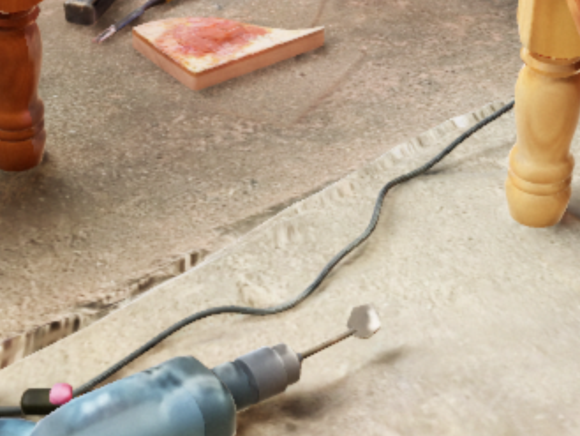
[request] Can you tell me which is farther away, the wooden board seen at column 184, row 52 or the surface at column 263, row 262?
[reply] I'd go with the wooden board seen at column 184, row 52.
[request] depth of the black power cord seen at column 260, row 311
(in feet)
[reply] Somewhere near 5.8 feet.
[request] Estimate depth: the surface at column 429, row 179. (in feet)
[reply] Maybe 6.5 feet.
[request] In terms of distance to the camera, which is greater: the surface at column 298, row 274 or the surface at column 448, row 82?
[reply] The surface at column 448, row 82.
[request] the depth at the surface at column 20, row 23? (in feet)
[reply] That's 6.4 feet.
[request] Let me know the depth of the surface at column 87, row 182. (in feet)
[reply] It's 6.7 feet away.
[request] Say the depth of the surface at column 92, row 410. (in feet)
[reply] The depth is 5.1 feet.
